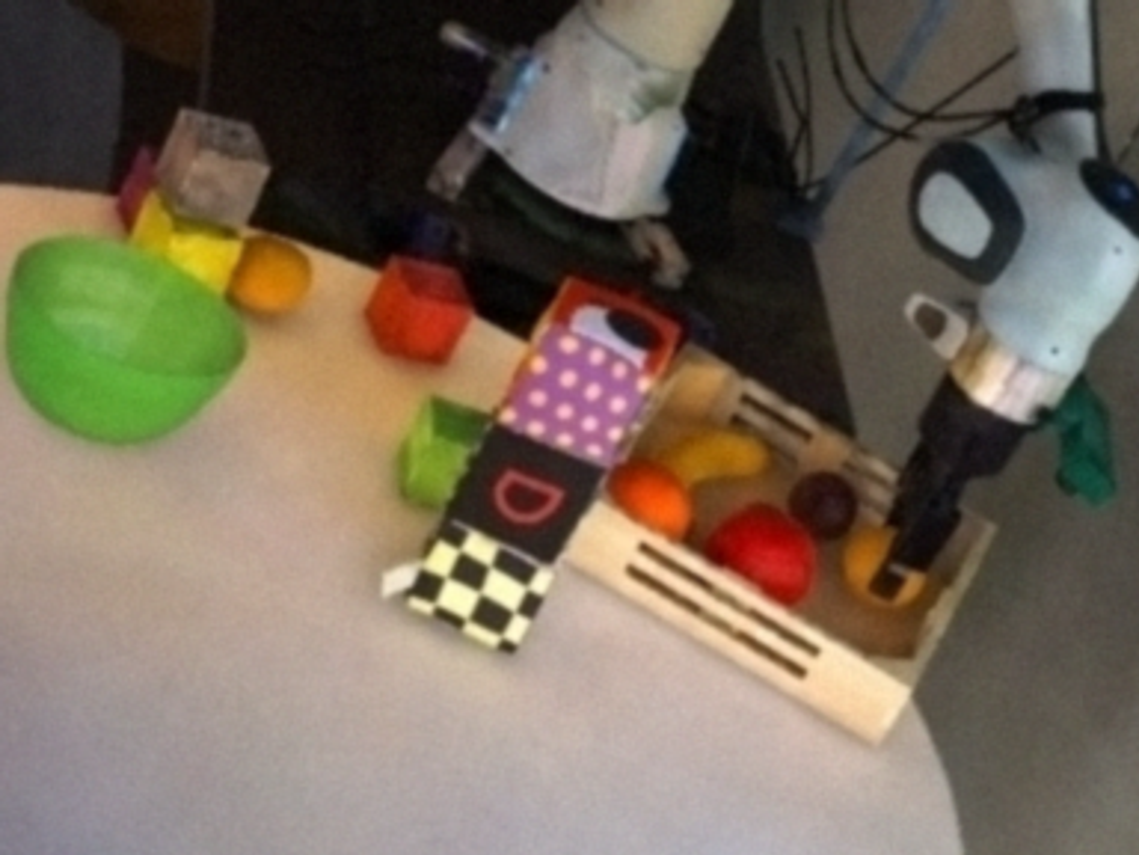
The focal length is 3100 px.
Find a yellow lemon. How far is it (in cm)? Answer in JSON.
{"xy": [265, 274], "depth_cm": 220.5}
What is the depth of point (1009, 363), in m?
2.190
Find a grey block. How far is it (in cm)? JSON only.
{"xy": [232, 161], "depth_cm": 216.2}
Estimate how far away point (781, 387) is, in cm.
264.4
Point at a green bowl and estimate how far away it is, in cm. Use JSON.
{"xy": [152, 319], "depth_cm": 206.4}
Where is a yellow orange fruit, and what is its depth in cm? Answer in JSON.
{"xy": [870, 544], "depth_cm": 229.9}
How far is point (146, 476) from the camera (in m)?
2.000
